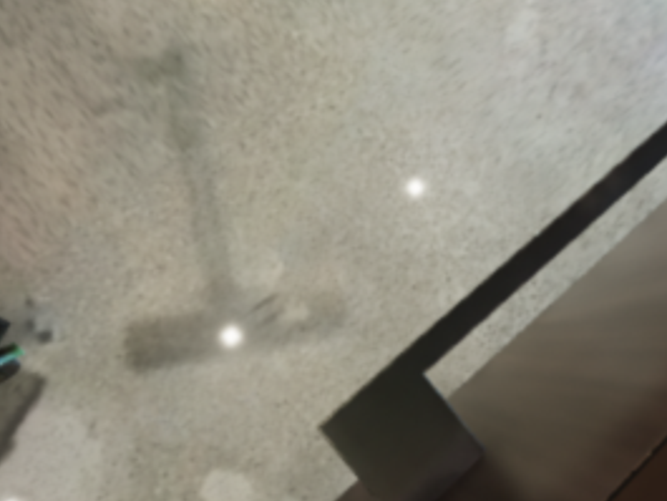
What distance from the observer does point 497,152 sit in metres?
0.977

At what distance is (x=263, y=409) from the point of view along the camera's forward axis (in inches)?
35.17

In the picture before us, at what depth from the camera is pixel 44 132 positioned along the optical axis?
3.120 feet

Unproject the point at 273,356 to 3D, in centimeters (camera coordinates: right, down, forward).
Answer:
(-8.5, 16.4, 90.7)

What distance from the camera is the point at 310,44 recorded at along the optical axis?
3.261 ft

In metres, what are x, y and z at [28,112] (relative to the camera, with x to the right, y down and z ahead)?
(-0.444, -0.206, 0.955)

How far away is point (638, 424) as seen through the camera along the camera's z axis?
0.116 m

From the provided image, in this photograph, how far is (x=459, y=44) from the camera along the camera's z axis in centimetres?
100.7

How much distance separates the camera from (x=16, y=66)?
966 mm

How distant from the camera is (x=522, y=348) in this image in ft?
0.766

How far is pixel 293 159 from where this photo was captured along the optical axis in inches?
37.78

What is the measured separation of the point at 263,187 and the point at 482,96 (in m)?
0.409

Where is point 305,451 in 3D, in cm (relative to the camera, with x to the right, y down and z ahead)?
(-3.5, 30.7, 88.5)
